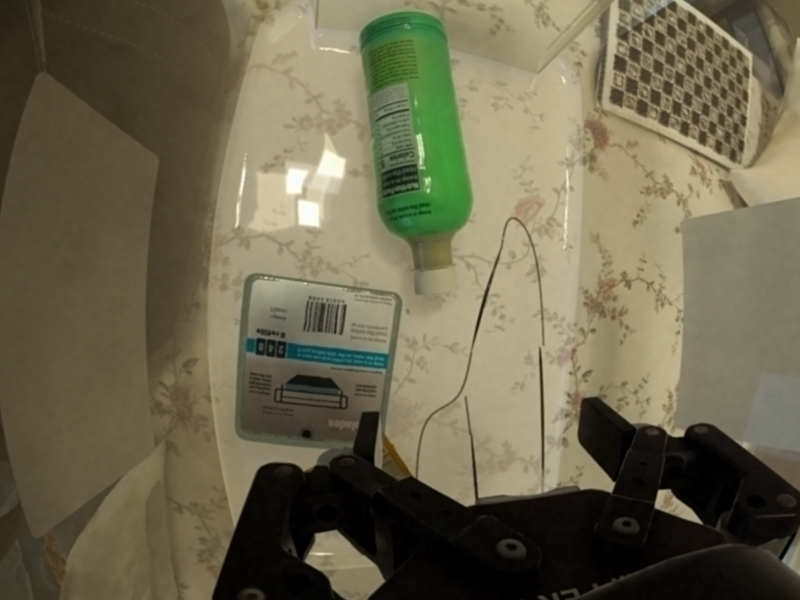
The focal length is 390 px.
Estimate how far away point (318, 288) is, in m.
0.23
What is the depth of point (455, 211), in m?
0.24
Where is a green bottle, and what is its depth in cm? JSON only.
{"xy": [416, 57], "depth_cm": 22.6}
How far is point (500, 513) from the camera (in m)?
0.08
